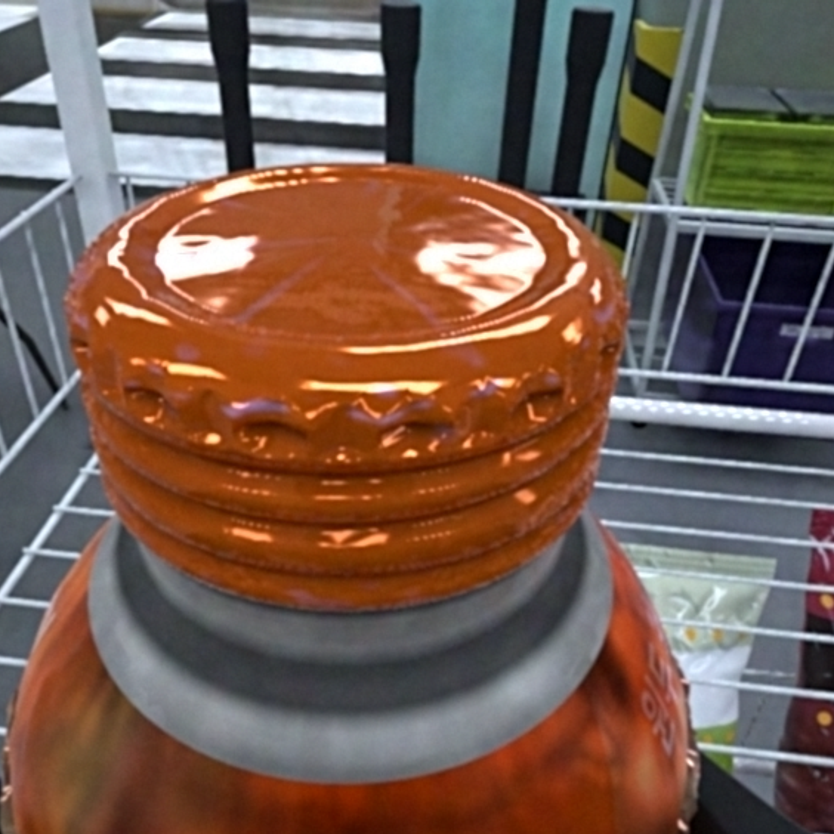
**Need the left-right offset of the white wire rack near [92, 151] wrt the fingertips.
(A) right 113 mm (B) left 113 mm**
(B)

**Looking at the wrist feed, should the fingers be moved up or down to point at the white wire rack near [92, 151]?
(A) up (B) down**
(A)

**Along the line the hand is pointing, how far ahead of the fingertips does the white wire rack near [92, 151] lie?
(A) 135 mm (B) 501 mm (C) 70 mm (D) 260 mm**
(D)

